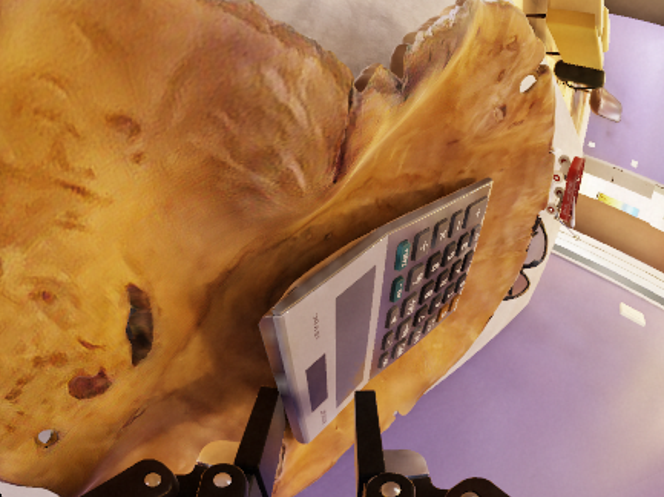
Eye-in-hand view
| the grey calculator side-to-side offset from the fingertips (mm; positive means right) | 31 |
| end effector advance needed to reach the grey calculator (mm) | 33 |
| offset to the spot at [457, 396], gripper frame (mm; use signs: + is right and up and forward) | (182, -243, 255) |
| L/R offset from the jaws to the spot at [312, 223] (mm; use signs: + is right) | -2 |
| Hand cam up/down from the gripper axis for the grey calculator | up |
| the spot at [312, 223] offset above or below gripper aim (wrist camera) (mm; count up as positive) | 64 |
